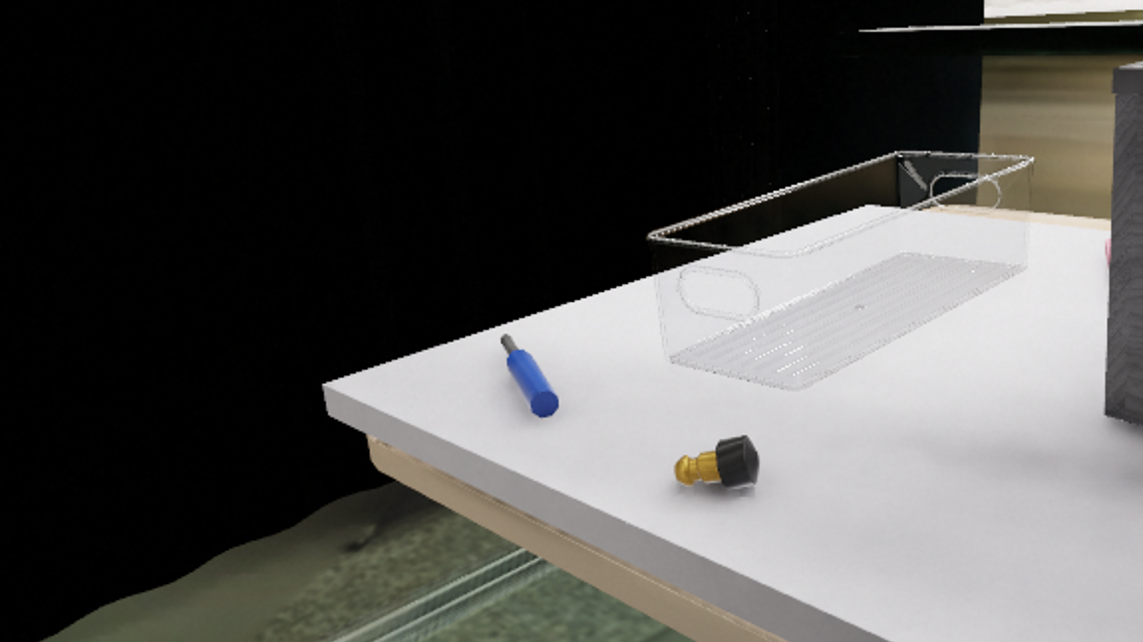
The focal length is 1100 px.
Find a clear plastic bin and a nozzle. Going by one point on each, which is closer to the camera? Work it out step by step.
Clear plastic bin: pixel (720, 281), depth ≈ 62.3 cm
Nozzle: pixel (706, 468), depth ≈ 44.5 cm
Comparison: 44.5 < 62.3
Answer: nozzle
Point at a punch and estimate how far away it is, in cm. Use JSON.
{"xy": [537, 400], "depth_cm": 53.7}
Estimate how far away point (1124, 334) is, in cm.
46.3
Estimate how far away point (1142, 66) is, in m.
0.432
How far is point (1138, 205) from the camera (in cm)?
44.3
